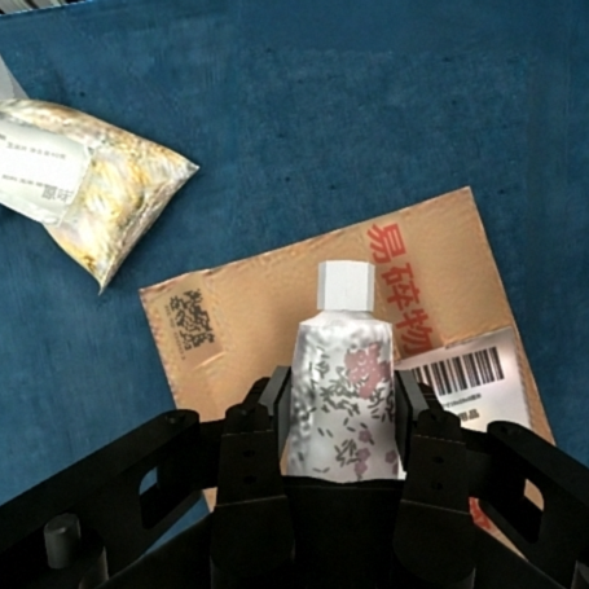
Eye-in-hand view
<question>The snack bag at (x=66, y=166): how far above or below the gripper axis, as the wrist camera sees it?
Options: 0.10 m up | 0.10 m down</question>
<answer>0.10 m up</answer>
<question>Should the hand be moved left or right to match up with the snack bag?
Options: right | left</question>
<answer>left</answer>
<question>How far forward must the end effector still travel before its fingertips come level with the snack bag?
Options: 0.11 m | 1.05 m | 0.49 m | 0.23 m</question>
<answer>0.11 m</answer>
